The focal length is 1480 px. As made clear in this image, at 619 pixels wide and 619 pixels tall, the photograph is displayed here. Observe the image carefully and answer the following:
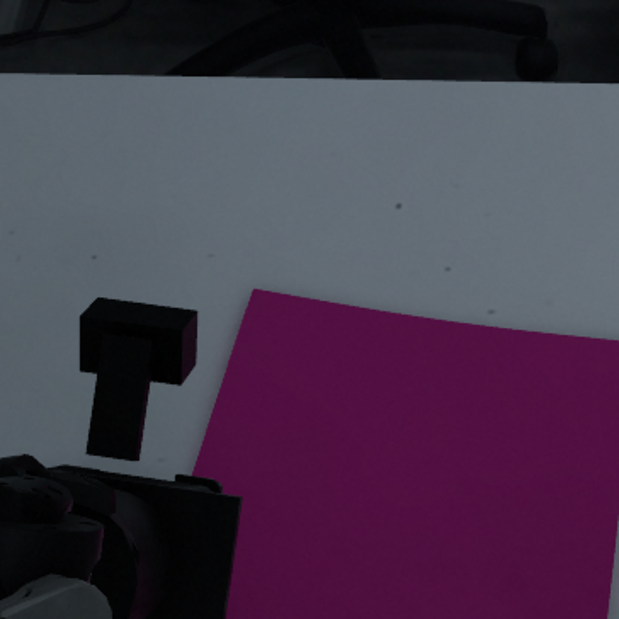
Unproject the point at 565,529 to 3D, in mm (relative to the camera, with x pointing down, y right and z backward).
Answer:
(108, 125, -717)

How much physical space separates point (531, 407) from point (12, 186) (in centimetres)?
34.4

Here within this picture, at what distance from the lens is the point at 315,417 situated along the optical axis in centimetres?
77.1

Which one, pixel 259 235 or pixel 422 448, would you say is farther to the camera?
pixel 259 235

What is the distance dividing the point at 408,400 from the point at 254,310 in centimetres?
10.4

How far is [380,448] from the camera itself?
75.7 cm

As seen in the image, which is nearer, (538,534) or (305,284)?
(538,534)

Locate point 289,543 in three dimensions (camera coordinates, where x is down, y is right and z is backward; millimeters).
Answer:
(114, -9, -721)

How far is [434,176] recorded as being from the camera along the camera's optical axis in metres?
0.894

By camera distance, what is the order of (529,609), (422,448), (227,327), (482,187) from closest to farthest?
1. (529,609)
2. (422,448)
3. (227,327)
4. (482,187)

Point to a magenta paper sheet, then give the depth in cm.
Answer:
(361, 448), 75.7 cm

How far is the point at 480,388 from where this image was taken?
30.64 inches

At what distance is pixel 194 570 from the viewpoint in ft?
1.955

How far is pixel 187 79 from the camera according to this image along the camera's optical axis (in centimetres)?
96.4

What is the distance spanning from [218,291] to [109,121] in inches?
6.47

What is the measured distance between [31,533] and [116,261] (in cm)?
41.1

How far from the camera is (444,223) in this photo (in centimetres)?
86.7

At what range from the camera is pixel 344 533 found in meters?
0.723
